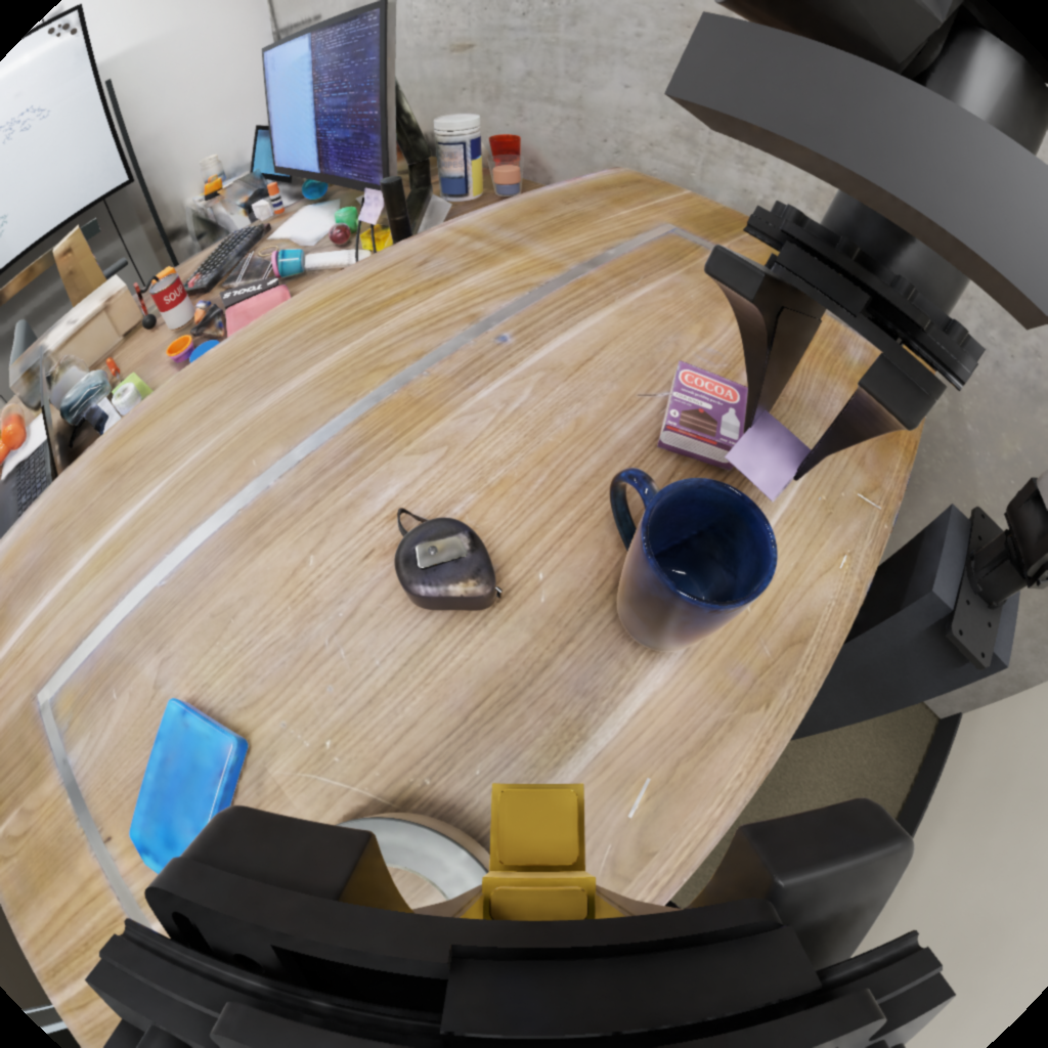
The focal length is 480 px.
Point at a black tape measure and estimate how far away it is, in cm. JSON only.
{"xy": [460, 565], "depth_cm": 31.7}
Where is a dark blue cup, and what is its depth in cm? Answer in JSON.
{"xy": [706, 531], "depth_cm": 30.6}
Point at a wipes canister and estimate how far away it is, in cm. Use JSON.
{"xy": [449, 131], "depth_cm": 79.8}
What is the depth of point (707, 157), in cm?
69.7
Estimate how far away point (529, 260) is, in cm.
58.3
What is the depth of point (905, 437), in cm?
44.1
